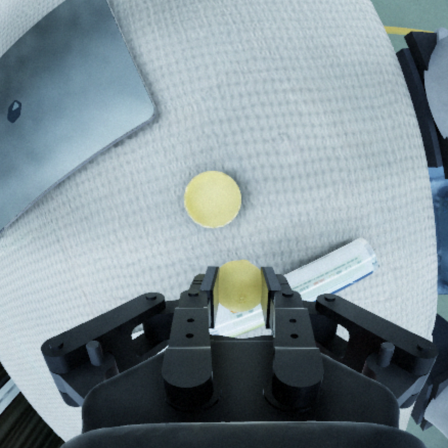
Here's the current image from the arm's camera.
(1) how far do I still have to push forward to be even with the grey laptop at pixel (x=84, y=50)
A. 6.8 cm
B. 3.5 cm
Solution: A.
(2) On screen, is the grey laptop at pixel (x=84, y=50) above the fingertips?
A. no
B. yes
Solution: B.
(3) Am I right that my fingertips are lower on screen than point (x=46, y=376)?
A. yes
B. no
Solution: B.
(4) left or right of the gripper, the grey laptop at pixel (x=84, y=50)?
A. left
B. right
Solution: A.
